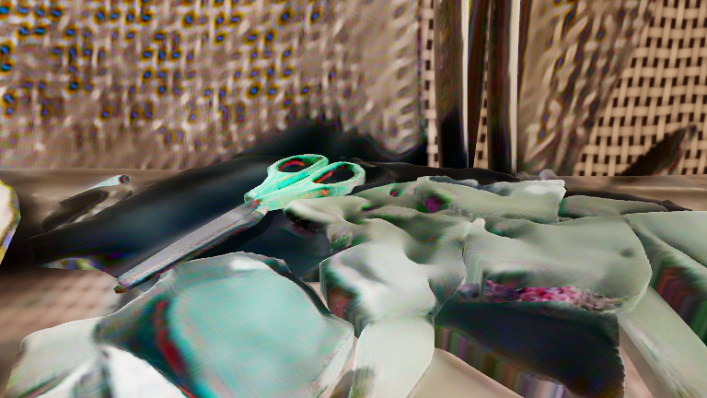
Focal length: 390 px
Query: Depth of the pale green fabric scrap near [562, 252] from the viewer? Reply in plain English.
Result: The pale green fabric scrap near [562, 252] lies at roughly 13.8cm from the camera.
Query: how far away is the crumpled green fabric scrap near [406, 258] from the camera in this shot
Reply in plain English.
Result: The distance between the camera and the crumpled green fabric scrap near [406, 258] comes out to 14.2cm.
Query: Could you estimate how far the black fabric scrap near [527, 361] is from the camera? Reply in plain English.
Result: From where the picture was taken, the black fabric scrap near [527, 361] is about 11.3cm away.
